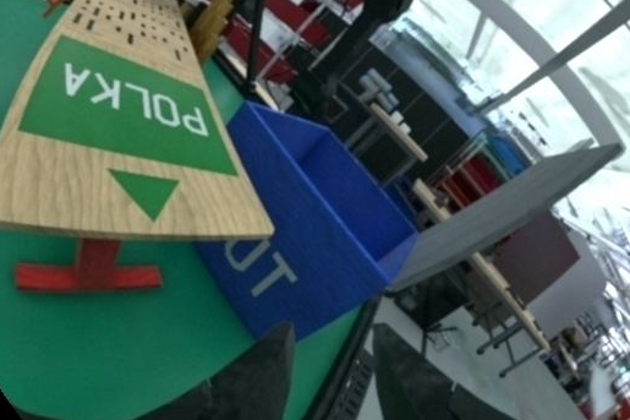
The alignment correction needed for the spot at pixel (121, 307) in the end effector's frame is 15.5 cm left and 5.6 cm down.
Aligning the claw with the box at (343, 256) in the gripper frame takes 0.4 cm right and 1.7 cm down.
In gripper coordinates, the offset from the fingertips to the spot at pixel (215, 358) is 9.5 cm left, 10.7 cm down and 8.5 cm forward.
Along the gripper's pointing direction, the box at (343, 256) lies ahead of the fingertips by 10.3 cm.
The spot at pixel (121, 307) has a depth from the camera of 14.0 cm.
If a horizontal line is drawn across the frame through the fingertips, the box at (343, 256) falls above it.
